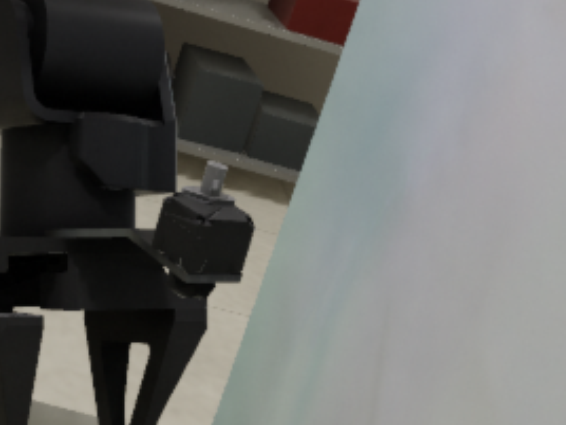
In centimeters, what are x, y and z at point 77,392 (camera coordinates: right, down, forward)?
(-38.9, 33.5, 215.7)

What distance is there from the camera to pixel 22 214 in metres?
0.449

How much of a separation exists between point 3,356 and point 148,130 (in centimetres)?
11.0

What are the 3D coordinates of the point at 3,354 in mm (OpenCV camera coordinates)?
(-103, 52, 419)

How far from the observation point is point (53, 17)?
0.440 metres

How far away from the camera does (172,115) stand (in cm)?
47.8

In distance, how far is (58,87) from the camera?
45.0cm

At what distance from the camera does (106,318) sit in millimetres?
503

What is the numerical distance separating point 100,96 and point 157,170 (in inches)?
1.51

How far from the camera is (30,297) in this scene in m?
0.477

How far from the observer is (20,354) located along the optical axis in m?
0.424

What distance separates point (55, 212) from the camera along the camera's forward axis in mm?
446

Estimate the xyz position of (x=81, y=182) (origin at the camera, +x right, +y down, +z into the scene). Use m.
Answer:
(-0.080, -0.011, 0.448)

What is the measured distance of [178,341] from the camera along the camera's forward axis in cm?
47.2
